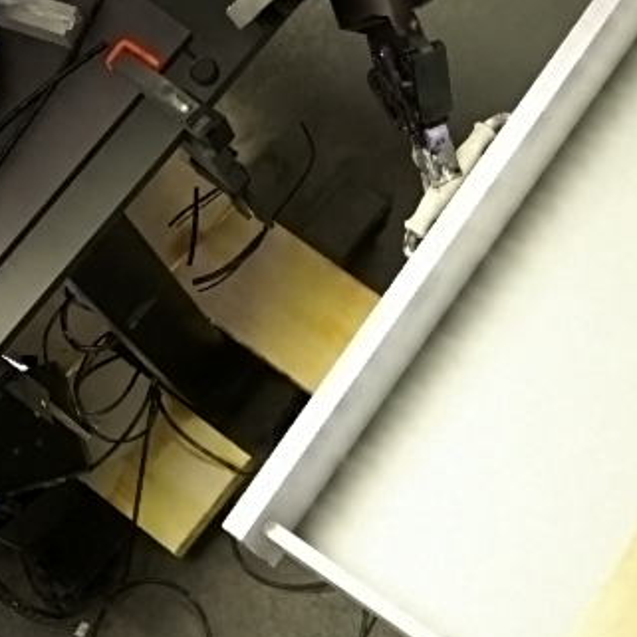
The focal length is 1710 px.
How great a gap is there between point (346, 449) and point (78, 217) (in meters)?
0.281

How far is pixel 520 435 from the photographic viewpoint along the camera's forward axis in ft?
4.136

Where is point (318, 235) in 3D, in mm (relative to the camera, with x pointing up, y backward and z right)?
(101, -2063, 0)

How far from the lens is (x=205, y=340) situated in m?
1.904

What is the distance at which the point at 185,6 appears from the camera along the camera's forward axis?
138.1 cm

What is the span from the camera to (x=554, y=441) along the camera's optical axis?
125.5cm

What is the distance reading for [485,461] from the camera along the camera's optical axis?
1259 mm

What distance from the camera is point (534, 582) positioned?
1.229 m

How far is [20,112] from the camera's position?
1.356 m

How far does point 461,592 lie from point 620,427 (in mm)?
166

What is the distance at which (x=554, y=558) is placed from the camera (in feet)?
4.041

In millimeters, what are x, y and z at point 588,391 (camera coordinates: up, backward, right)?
(-55, -1262, 200)

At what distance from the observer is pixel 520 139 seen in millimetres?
1214

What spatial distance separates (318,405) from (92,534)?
88.1cm

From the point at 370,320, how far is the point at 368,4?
232 millimetres

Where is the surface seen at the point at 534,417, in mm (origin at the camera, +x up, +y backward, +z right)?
(-73, -1263, 160)
